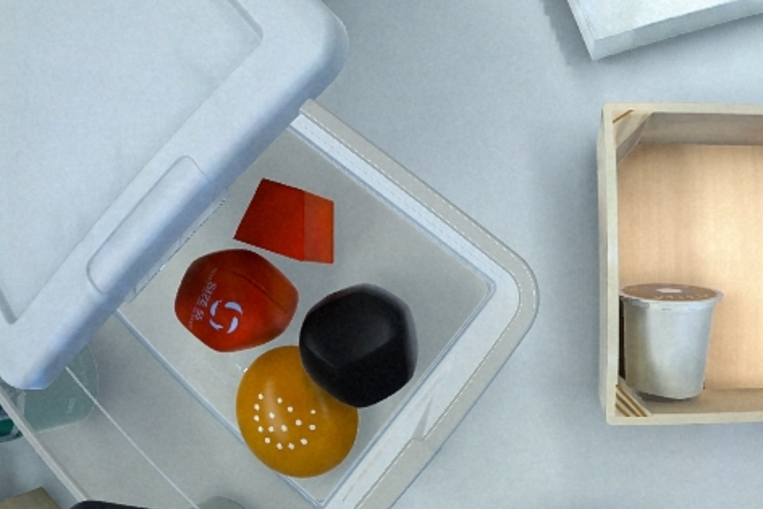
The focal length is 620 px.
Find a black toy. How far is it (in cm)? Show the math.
Pixel: (361, 327)
Edges: (305, 372), (413, 318)
Size in the image = sqrt((413 - 305)^2 + (372 - 318)^2) = 121 px
Physical size: about 5.5 cm
Distance from the camera = focal length * physical size / size in the image = 620 * 5.5 / 121 = 28.2 cm
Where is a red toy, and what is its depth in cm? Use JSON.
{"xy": [254, 301], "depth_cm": 29.1}
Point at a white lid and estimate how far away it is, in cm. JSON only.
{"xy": [23, 92], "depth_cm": 22.3}
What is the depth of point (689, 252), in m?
0.293
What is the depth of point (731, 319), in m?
0.289
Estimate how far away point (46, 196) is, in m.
0.216
